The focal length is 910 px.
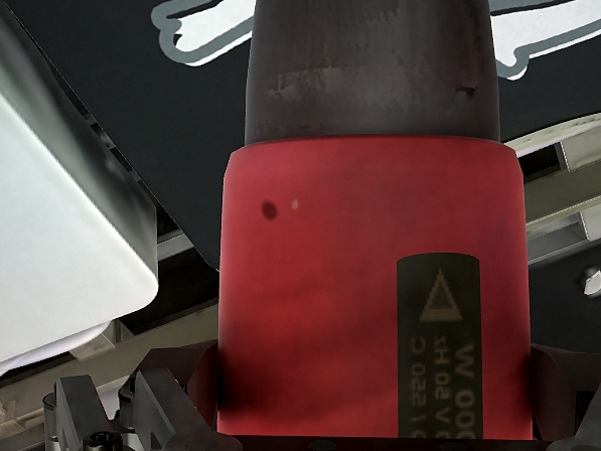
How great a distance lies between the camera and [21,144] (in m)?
0.614

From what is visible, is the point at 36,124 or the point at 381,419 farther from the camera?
the point at 36,124

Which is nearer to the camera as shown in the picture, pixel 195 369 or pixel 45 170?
pixel 195 369

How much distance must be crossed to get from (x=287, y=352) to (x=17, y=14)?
42.6 centimetres

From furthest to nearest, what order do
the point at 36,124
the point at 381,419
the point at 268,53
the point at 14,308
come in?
the point at 14,308
the point at 36,124
the point at 268,53
the point at 381,419

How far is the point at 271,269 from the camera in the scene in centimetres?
19.0

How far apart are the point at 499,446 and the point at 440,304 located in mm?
48

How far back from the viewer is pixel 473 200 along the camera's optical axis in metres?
0.188

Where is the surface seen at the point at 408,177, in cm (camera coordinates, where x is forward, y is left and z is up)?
(18.3, -2.2, 1.0)

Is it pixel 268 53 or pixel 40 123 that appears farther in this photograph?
pixel 40 123

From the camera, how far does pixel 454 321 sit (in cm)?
18.4

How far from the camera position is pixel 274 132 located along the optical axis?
0.199 m

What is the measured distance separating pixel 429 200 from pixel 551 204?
56.3cm

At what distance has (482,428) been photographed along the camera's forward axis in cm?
18.6

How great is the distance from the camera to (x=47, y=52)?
56.8 centimetres

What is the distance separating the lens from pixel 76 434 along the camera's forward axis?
128 millimetres

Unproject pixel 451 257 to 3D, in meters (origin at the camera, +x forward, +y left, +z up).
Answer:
(0.184, -0.031, -0.006)

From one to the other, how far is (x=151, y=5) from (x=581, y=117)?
12.65 inches

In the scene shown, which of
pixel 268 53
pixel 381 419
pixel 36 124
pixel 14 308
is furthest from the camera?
pixel 14 308

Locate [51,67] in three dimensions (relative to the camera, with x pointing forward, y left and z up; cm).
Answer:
(142.3, 39.1, 24.7)

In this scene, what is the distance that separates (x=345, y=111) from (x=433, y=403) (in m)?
0.062

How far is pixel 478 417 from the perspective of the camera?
186mm

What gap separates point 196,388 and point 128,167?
2.665 ft
